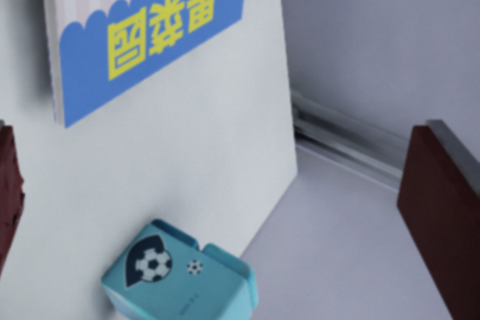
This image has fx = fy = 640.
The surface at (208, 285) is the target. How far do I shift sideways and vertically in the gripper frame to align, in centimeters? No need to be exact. Right 1 centimetre, down 19 centimetres
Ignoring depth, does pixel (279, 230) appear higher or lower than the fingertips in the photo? Lower
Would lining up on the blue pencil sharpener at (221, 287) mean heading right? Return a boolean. True
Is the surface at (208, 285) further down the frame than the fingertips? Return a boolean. True
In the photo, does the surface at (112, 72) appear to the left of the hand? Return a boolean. True
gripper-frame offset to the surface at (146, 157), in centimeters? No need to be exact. Left 3 centimetres, down 13 centimetres, forward 21 centimetres
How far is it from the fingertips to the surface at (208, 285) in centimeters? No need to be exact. 25 centimetres
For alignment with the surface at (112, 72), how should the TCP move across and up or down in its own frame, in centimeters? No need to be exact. Left 4 centimetres, down 4 centimetres
